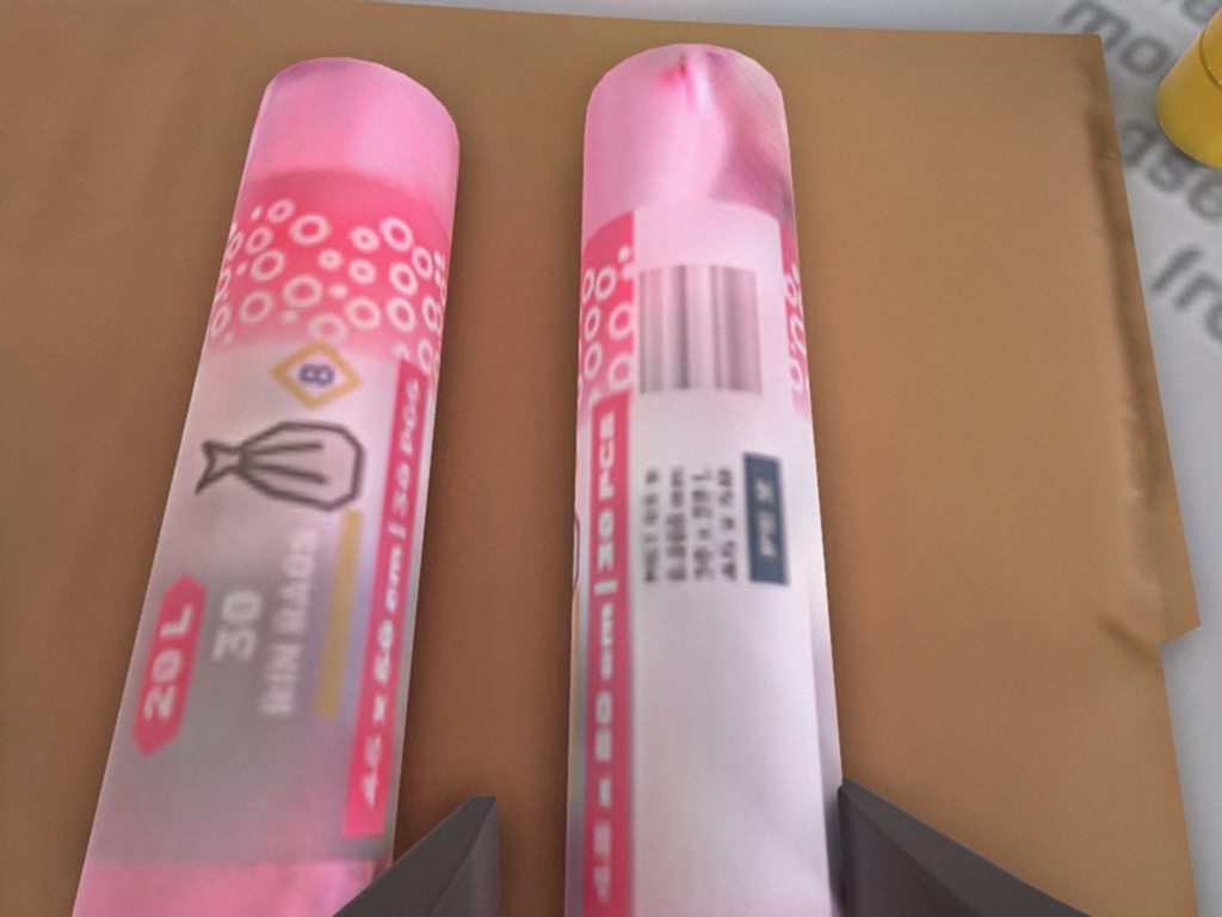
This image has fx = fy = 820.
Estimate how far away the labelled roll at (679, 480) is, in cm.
9.5
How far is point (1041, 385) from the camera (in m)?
0.120
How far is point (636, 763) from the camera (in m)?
0.079
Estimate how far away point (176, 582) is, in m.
0.087
